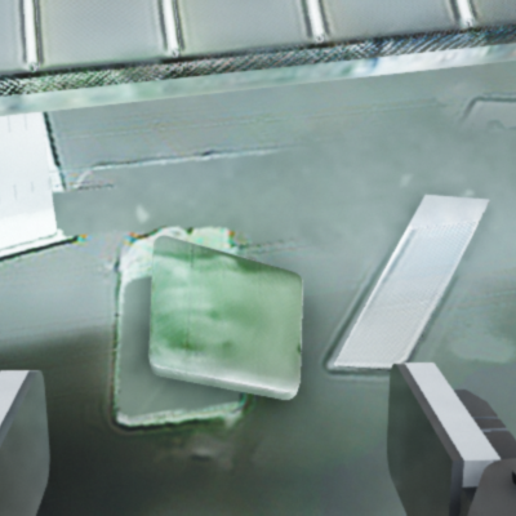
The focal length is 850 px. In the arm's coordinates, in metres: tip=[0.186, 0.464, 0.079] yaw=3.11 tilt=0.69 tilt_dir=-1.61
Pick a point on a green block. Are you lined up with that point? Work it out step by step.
Green block: at (230, 328)
Where the gripper would land if lowered vertically: (215, 482)
Error right in the image: about 0.005 m
Error up in the image: about 0.036 m
Image right, in the arm's axes = (cos(yaw), sin(yaw)) = (cos(3.11), sin(3.11)) = (-1.000, 0.032)
Image up, in the arm's axes = (-sin(yaw), cos(yaw)) = (-0.032, -1.000)
Move = error right * image right + error up * image up = 0.005 * (-1.000, 0.032) + 0.036 * (-0.032, -1.000) = (-0.006, -0.036) m
New position = tip + move = (0.186, 0.464) + (-0.006, -0.036) = (0.180, 0.428) m
Distance to move = sqrt((-0.006)^2 + (-0.036)^2) = 0.036 m
Lined up (within 0.02 m)? 0.036 >= 0.02, so no
